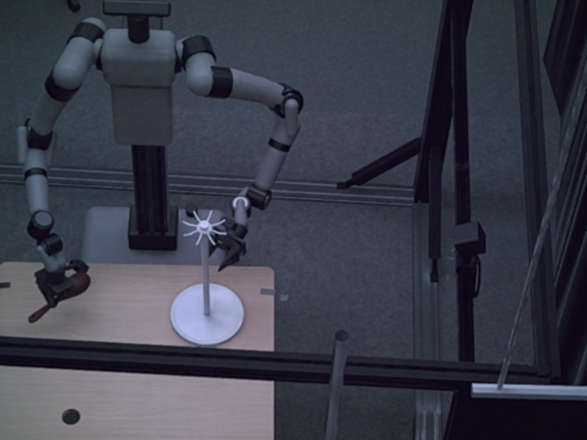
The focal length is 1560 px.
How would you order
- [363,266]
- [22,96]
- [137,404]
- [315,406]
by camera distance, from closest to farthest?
[137,404], [315,406], [363,266], [22,96]

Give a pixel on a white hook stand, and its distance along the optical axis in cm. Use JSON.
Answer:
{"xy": [194, 318], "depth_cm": 442.2}

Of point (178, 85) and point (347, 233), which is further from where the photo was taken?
point (178, 85)

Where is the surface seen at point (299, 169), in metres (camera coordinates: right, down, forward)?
(0.021, -0.182, 5.587)

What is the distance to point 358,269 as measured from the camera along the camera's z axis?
5.328m

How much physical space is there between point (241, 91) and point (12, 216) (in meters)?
1.503

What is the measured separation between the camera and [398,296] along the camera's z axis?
5.266 meters

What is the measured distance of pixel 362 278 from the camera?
530.6 centimetres

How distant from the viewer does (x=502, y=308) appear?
525.2 cm

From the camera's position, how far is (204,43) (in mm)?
4215

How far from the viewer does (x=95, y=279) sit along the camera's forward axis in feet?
14.775

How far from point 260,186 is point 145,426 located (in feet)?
2.411

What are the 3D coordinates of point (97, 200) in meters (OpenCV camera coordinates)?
(-0.687, -0.068, 5.464)

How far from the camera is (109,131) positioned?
5.660m

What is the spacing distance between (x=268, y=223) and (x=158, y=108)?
115.2 centimetres

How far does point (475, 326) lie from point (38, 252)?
1664 millimetres

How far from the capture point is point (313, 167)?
5.594 metres

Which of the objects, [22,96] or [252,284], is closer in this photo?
[252,284]
